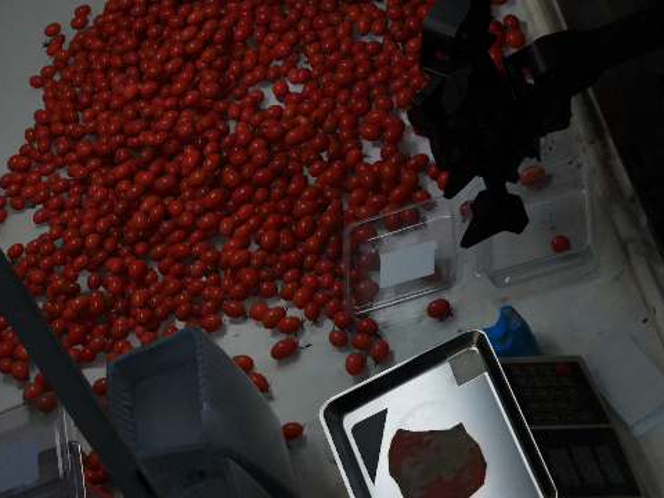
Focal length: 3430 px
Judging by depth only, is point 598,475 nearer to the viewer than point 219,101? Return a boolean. True
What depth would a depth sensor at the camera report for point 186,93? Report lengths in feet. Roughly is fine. It's about 16 feet away.
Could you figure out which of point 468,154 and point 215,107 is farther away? Point 215,107, it's more distant.
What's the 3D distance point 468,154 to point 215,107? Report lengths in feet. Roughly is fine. Best guess: 3 feet.
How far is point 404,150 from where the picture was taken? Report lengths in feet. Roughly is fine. Maybe 15 feet.
